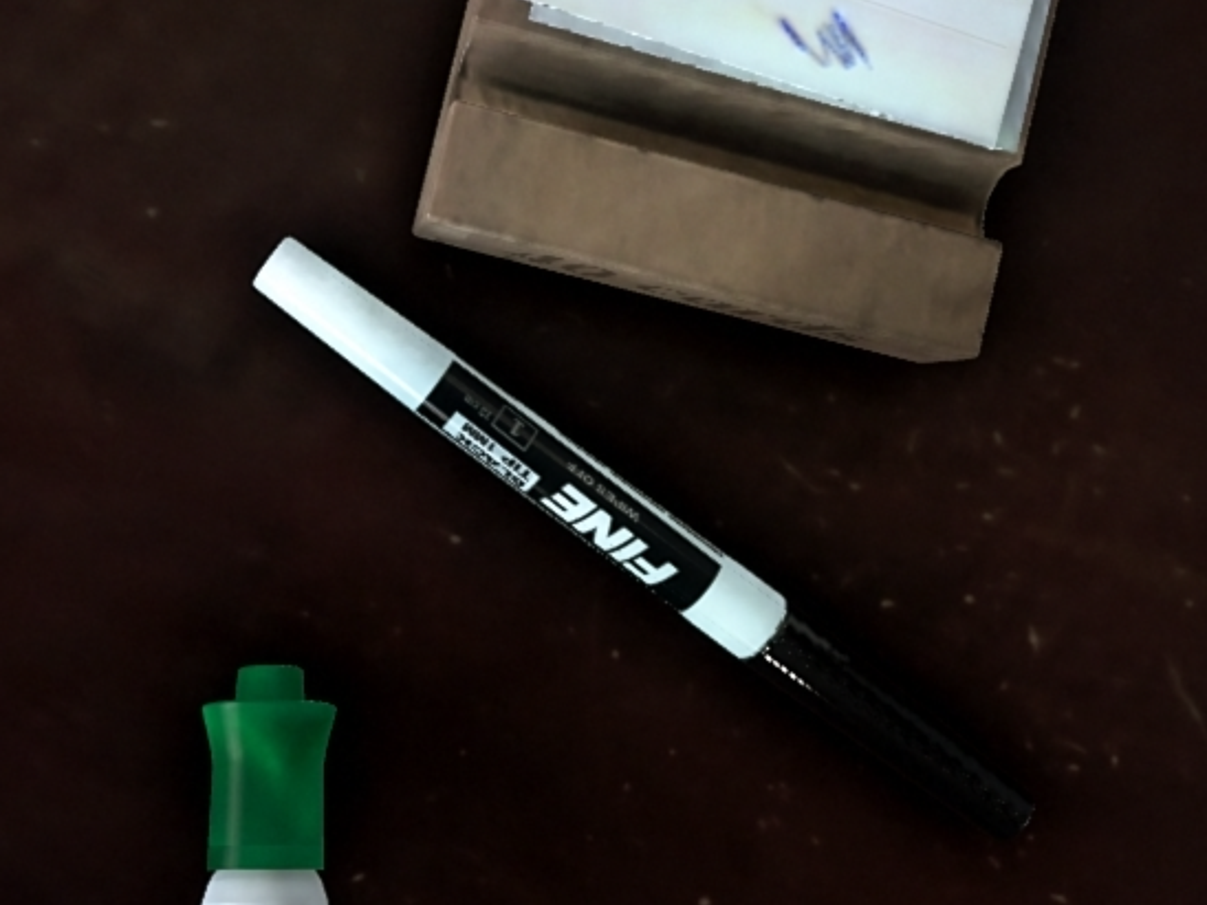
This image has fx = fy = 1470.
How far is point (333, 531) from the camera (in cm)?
21.3
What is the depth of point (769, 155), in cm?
21.1
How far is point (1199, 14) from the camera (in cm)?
22.9
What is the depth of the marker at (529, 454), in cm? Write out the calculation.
Actual size ≈ 8.9 cm
Edge pixels: (268, 258), (772, 636)
Size in pixels = sqrt((772 - 268)^2 + (636 - 258)^2) = 630 px
Depth = focal length * actual size / size in pixels = 1470 * 8.9 / 630 = 20.8 cm
